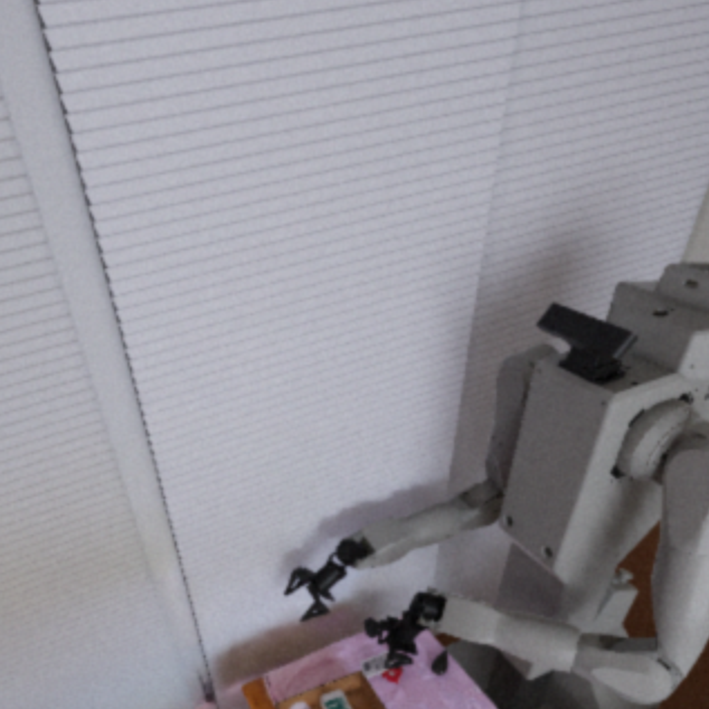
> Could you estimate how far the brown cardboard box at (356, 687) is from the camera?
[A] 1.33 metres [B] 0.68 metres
A
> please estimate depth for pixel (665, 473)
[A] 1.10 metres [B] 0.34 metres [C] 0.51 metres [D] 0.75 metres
A
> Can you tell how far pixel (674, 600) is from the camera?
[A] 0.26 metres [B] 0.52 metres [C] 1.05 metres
C
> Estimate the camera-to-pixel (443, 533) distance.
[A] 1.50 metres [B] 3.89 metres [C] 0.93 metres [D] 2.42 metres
A
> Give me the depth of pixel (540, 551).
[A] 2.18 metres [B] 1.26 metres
B
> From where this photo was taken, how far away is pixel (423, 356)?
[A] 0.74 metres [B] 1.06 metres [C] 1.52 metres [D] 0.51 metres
C
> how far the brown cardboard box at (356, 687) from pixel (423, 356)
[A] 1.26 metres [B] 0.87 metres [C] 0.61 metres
B
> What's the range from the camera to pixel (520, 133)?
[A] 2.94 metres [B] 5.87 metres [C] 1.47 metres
C
